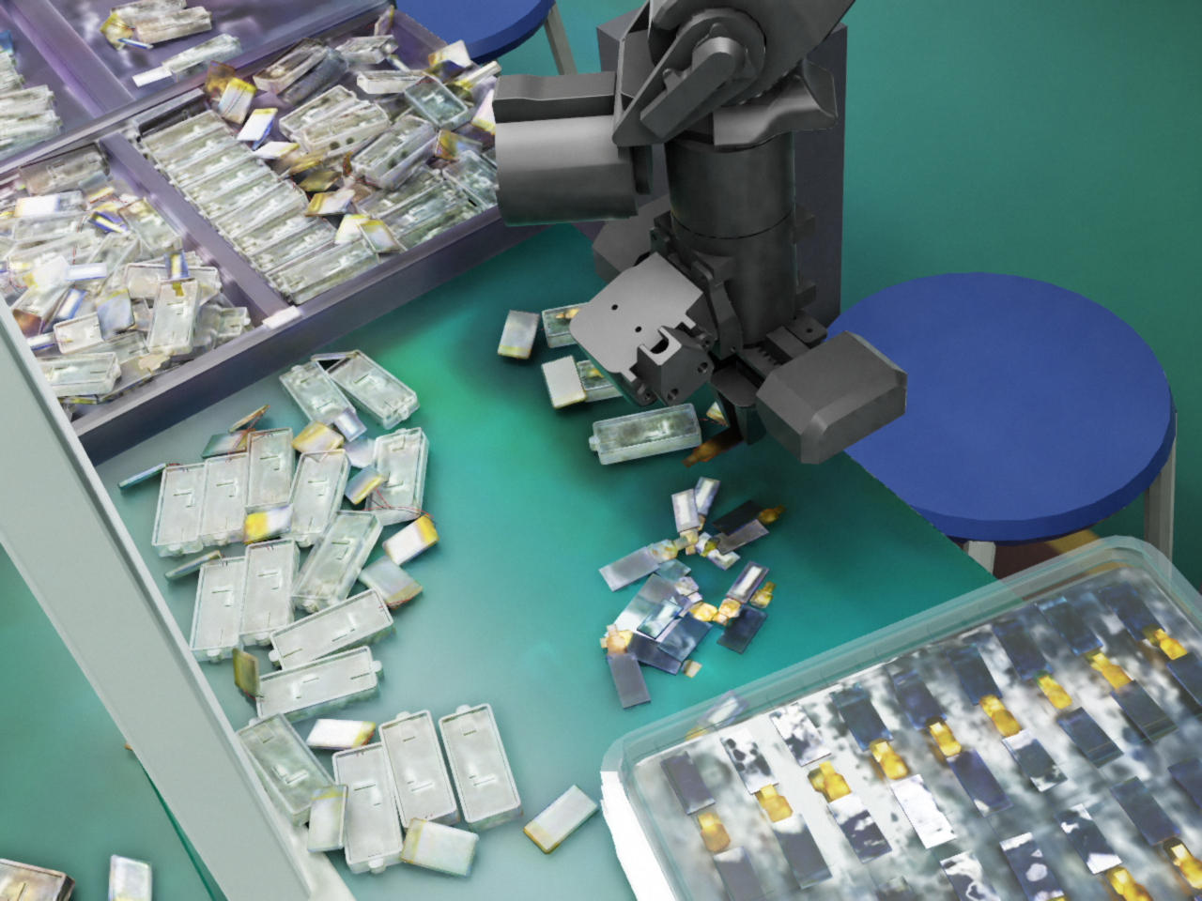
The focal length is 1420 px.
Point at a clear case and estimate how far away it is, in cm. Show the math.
Location: (329, 584)
Opposite edges: (307, 611), (364, 510)
Size in the image = √((364 − 307)² + (611 − 510)²) = 116 px
Actual size ≈ 6.5 cm
Distance = focal length × actual size / size in the image = 1420 × 6.5 / 116 = 79.6 cm
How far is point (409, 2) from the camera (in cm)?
169.7
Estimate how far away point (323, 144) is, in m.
0.98
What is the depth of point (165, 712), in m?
0.51
